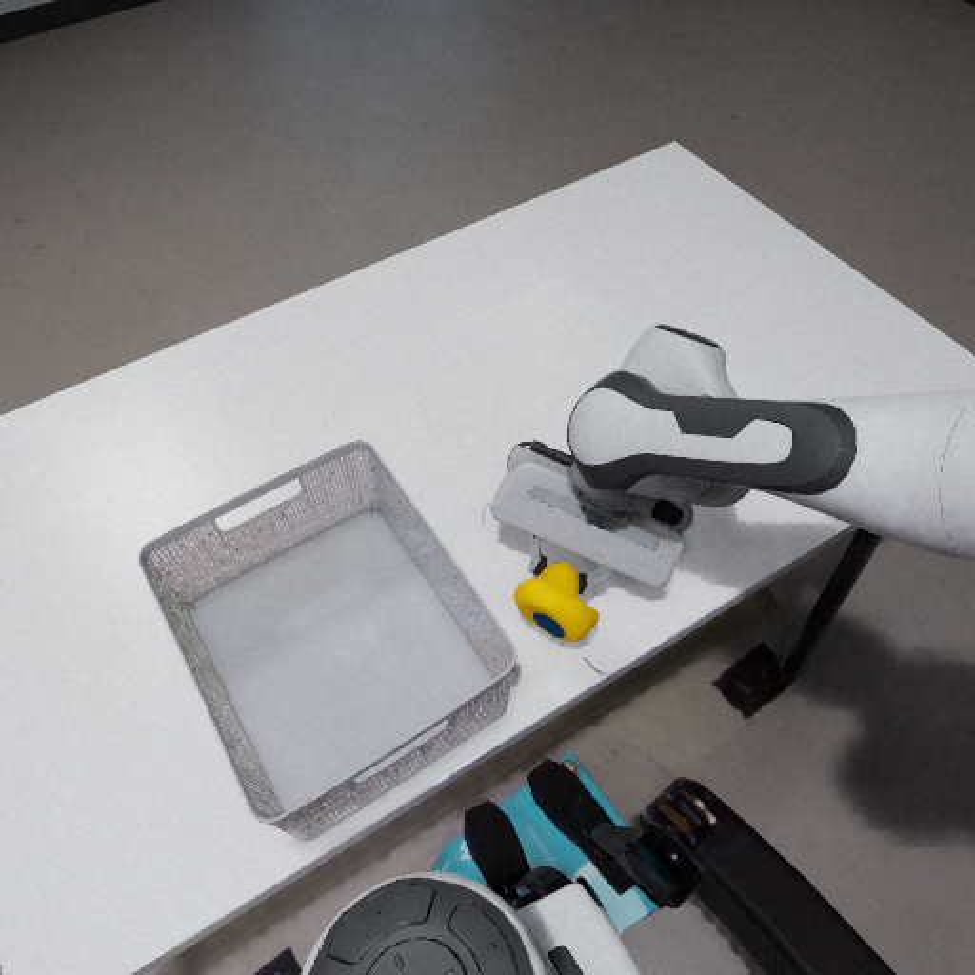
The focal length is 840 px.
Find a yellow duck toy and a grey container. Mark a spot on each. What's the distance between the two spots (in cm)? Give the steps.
Yellow duck toy: at (560, 598), depth: about 85.7 cm
Grey container: at (282, 629), depth: about 96.2 cm
Offset in the image plane: about 31.2 cm
Depth offset = 96.2 - 85.7 = 10.5 cm
Straight-line distance = sqrt(offset in the image plane^2 + depth offset^2) = sqrt(31.2^2 + 10.5^2) = 32.9 cm
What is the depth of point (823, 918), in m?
0.94
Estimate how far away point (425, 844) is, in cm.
154.1
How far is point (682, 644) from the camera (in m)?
1.76
